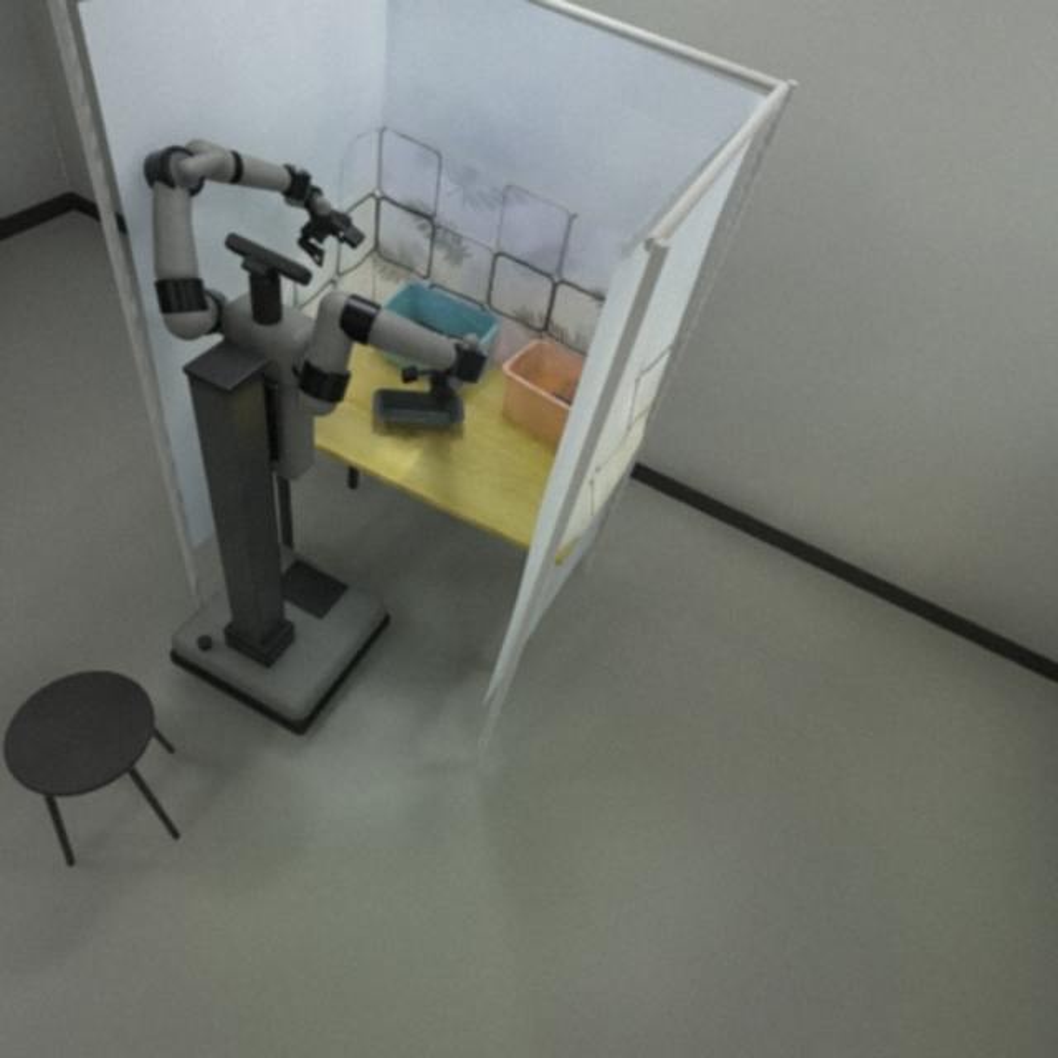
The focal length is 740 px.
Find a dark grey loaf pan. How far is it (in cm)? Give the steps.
Pixel: (422, 409)
Edges: (372, 407), (464, 413)
Size in pixels = sqrt((464 - 372)^2 + (413 - 407)^2) = 92 px
Real size: about 25.6 cm
Depth = focal length * real size / size in pixels = 740 * 25.6 / 92 = 205.9 cm
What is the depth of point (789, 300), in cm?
249.2
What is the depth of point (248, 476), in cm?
161.9
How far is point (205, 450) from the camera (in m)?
1.58
